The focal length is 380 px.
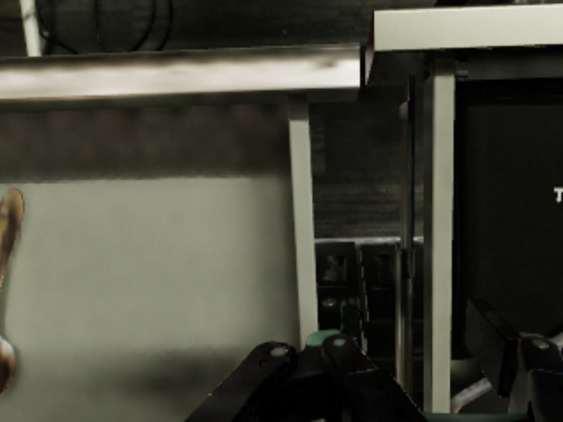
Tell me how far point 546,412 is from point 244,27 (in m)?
1.085

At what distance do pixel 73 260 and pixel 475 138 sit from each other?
0.927 feet

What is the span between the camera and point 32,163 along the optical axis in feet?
0.953

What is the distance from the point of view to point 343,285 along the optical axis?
1.888ft

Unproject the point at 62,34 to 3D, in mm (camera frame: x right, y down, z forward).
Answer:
(-550, -465, 1108)

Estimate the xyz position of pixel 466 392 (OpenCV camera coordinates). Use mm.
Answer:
(115, 111, 211)

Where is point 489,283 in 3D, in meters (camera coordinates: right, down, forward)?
(0.127, 0.043, 0.205)

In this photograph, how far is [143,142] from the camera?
273 millimetres

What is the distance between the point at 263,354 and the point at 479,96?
0.571ft

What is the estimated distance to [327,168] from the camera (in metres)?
1.026

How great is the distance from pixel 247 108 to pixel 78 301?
0.186 meters

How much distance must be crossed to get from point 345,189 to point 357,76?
87.4 centimetres

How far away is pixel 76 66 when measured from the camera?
190 millimetres

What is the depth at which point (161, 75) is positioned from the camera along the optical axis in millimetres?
183

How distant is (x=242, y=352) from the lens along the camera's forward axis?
284 mm

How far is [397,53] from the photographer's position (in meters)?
0.162

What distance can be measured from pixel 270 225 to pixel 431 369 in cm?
13.7

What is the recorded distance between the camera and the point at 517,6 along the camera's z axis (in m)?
0.146
